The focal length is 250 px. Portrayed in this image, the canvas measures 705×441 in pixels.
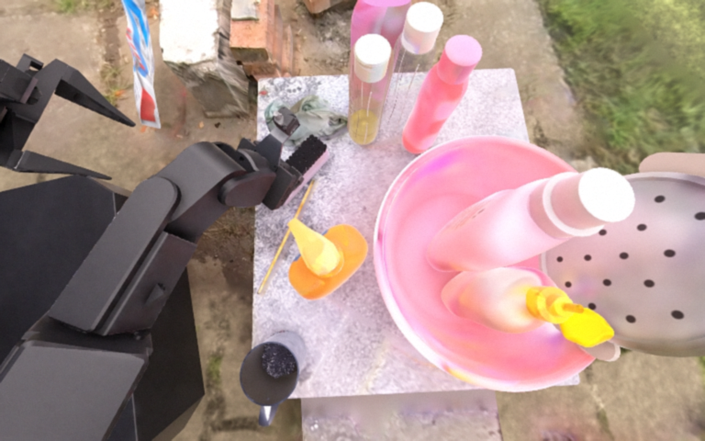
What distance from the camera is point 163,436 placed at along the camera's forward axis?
51.6cm

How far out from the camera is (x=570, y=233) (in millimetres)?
224

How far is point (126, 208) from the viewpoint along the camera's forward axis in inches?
9.71

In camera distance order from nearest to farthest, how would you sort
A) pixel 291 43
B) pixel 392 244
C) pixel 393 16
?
pixel 393 16 → pixel 392 244 → pixel 291 43

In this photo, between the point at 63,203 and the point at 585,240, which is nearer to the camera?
the point at 585,240

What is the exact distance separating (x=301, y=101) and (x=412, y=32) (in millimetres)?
259

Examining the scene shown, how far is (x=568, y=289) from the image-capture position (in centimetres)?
32.0

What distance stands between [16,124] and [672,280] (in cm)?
69.5

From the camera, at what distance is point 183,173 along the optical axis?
274 millimetres

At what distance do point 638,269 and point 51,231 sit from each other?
93.4cm

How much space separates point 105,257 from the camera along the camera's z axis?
23.2 cm

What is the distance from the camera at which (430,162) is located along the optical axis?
0.379m

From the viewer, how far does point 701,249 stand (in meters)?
0.227

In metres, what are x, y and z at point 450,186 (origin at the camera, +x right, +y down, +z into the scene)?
(0.185, -0.065, 0.476)

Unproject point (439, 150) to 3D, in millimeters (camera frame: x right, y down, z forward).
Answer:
(128, -103, 371)

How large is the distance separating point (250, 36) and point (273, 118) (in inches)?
20.94

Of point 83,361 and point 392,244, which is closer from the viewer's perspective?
point 83,361
